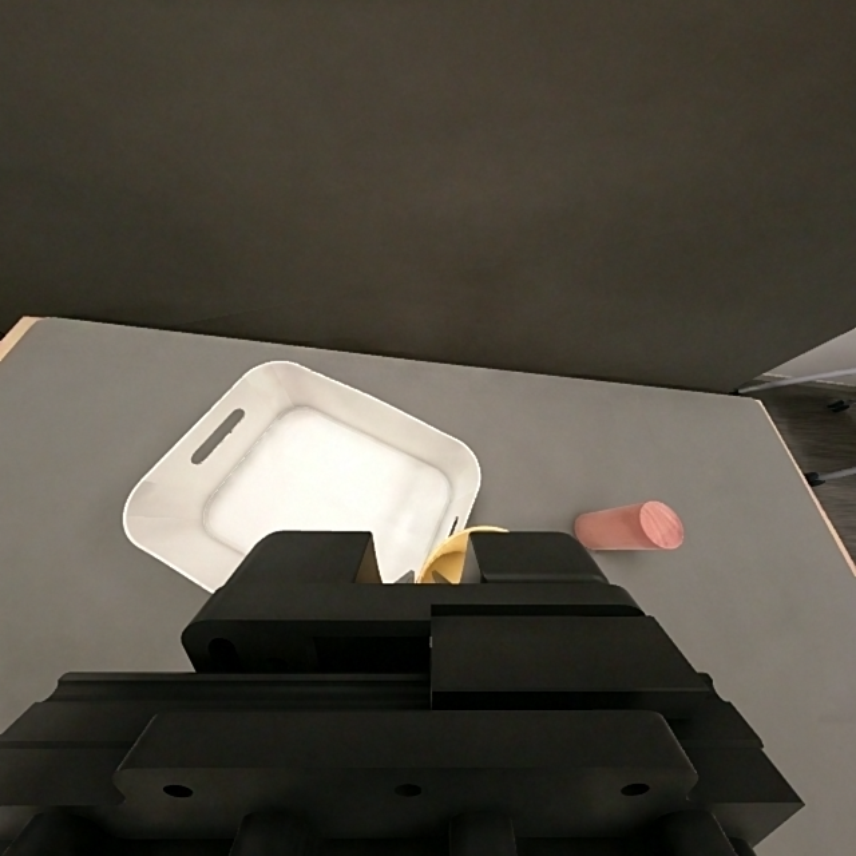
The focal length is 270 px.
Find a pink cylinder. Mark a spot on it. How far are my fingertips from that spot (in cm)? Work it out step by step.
Where the fingertips would meet: at (422, 578), depth ~ 14.6 cm
Pink cylinder: at (668, 528), depth ~ 25.9 cm
Forward = object depth - fingertip depth = 25.9 - 14.6 = 11.3 cm
Right of the fingertips ~ 23.5 cm
Down from the fingertips ~ 1.6 cm
Distance = sqrt(forward**2 + right**2 + down**2) = sqrt(11.3**2 + 23.5**2 + 1.6**2) = 26.1 cm
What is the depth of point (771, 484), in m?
0.42
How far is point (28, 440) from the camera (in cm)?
31.9
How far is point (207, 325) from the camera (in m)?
0.43
